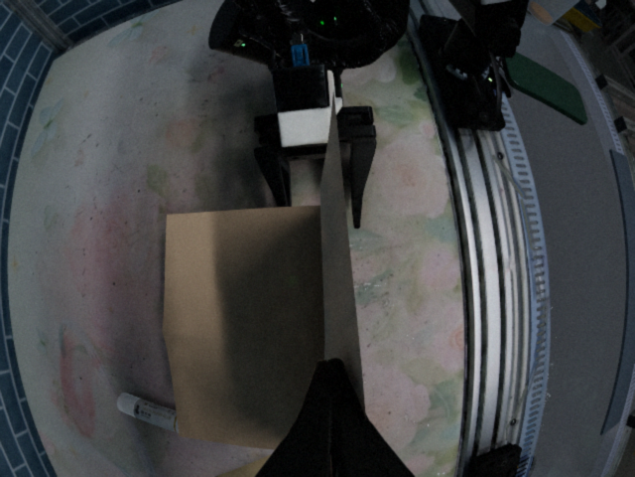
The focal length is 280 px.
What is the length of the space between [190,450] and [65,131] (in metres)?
0.499

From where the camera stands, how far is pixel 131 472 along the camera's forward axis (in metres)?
0.231

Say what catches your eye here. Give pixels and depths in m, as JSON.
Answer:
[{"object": "white glue stick", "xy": [169, 422], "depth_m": 0.223}, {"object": "brown folded paper", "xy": [221, 265], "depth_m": 0.195}, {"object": "green rectangular slab", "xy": [537, 77], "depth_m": 0.298}]

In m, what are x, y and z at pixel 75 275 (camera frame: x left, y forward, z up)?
(0.318, 0.265, -0.049)

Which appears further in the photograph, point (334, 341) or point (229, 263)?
point (229, 263)

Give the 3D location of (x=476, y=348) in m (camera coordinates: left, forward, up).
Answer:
(-0.181, 0.262, -0.125)

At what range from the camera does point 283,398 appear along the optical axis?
175 mm

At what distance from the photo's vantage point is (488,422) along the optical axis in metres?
0.249

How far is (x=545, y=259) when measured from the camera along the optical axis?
0.273 meters

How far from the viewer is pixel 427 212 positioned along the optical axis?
28.0 cm

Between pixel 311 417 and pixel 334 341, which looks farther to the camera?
pixel 334 341

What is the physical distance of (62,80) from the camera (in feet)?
1.007

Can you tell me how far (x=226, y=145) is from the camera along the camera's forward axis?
28.7 cm

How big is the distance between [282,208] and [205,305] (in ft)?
0.301

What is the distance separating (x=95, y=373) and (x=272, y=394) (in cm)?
27.6

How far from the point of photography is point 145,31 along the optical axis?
0.316 metres

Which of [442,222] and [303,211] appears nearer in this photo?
[303,211]

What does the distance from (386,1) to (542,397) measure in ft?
1.588
